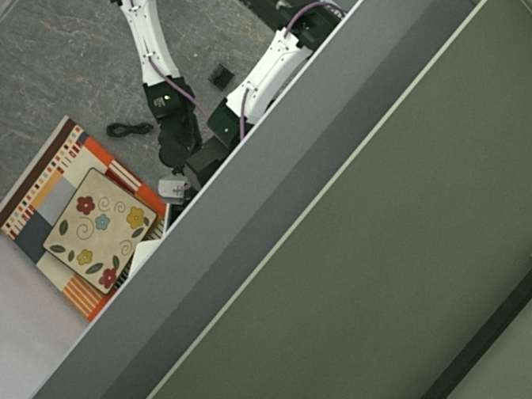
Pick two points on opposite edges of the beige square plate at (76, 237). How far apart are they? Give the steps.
Actual span ≈ 20.8 cm
Edge pixels: (73, 271), (125, 190)
Span in the image = sqrt((125 - 73)^2 + (271 - 190)^2) = 96 px
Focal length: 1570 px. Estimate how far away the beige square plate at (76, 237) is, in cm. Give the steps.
Depth = focal length * actual span / span in the image = 1570 * 20.8 / 96 = 340.2 cm
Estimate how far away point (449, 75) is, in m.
2.25
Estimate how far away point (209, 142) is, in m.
2.90
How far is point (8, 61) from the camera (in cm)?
360.4
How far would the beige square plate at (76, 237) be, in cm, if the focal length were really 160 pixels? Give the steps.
Depth = focal length * actual span / span in the image = 160 * 20.8 / 96 = 34.7 cm
